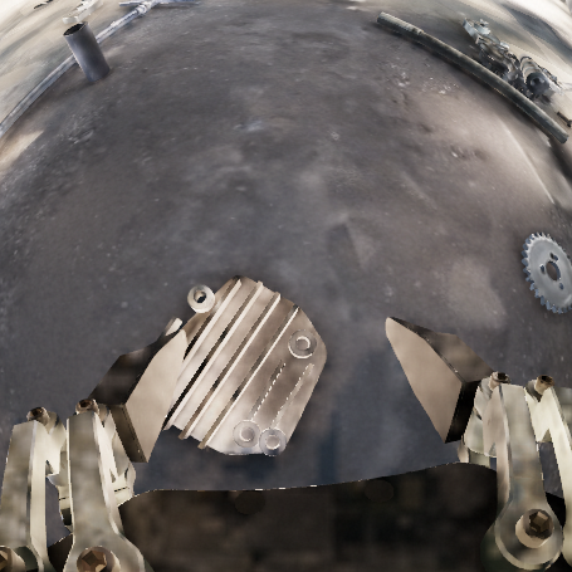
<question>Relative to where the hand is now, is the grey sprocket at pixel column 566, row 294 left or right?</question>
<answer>right</answer>
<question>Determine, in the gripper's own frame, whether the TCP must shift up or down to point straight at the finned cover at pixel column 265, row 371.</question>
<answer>down</answer>
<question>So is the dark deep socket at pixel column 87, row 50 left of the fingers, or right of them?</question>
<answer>left</answer>
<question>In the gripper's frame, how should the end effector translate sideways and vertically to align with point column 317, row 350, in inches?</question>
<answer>0.7 inches right / 0.8 inches down</answer>
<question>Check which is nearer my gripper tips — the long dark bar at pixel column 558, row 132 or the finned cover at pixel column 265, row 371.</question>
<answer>the finned cover</answer>
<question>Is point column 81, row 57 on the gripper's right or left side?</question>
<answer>left</answer>
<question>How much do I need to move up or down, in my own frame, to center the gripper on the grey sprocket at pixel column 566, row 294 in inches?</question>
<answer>0.3 inches up</answer>
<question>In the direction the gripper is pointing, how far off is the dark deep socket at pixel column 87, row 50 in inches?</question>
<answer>6.6 inches</answer>
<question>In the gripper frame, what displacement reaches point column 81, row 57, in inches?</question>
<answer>7.5 inches left / 8.2 inches up / 6.7 inches forward</answer>
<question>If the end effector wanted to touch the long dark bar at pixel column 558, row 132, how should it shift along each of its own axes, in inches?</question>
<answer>11.5 inches right / 6.1 inches up / 5.5 inches forward</answer>
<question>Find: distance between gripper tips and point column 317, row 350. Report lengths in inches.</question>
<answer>1.2 inches</answer>
